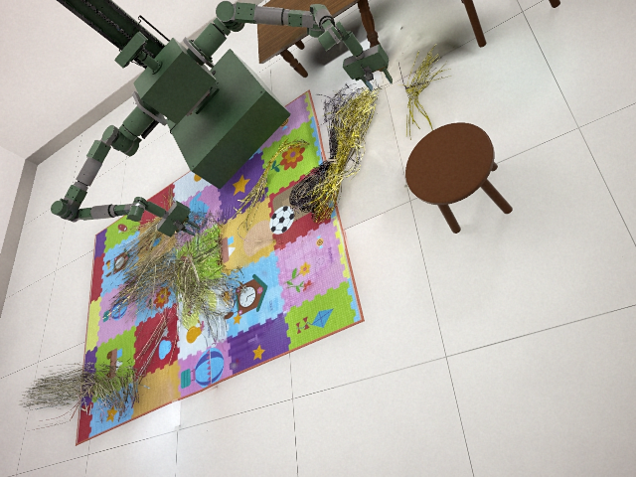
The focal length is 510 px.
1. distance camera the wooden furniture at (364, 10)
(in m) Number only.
2.17
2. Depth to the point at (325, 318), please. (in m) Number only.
1.91
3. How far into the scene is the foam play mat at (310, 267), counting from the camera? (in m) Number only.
2.05
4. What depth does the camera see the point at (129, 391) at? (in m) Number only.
2.37
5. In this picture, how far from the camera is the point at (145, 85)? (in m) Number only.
2.17
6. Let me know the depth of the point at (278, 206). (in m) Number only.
2.30
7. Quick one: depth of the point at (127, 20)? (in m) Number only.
2.18
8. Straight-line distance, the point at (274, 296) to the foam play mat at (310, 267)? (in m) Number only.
0.20
